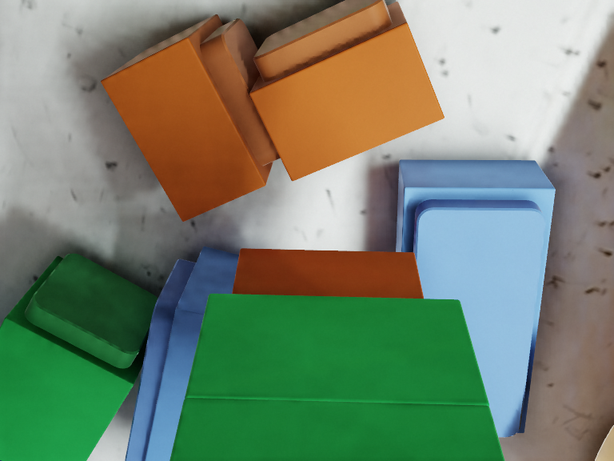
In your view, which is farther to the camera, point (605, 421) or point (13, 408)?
point (605, 421)

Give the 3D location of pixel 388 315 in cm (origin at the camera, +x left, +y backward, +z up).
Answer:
(-1.0, -8.9, -1.0)

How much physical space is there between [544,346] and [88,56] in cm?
13.4

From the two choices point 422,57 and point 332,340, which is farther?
point 422,57

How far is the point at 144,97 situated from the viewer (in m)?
0.140

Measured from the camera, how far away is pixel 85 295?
0.572 feet

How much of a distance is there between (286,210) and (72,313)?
0.182 feet

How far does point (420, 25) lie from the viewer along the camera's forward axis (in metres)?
0.162

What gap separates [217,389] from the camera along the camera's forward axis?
3.05 inches

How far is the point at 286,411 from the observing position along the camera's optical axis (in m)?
0.075

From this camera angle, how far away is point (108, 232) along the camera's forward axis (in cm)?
18.7

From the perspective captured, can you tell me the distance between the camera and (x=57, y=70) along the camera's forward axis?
0.561 ft

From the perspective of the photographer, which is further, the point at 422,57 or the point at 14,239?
the point at 14,239

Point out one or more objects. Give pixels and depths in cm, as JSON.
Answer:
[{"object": "orange-brown toy brick", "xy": [355, 68], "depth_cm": 13.5}, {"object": "brown toy brick", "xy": [170, 114], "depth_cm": 14.1}, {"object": "long green toy brick", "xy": [310, 327], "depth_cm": 8.7}]

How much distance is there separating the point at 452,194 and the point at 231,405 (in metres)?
0.094

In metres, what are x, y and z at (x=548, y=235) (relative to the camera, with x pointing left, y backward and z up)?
(-0.052, -0.159, -0.001)

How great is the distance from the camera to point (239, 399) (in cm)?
7.6

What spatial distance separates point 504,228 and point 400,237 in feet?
0.080
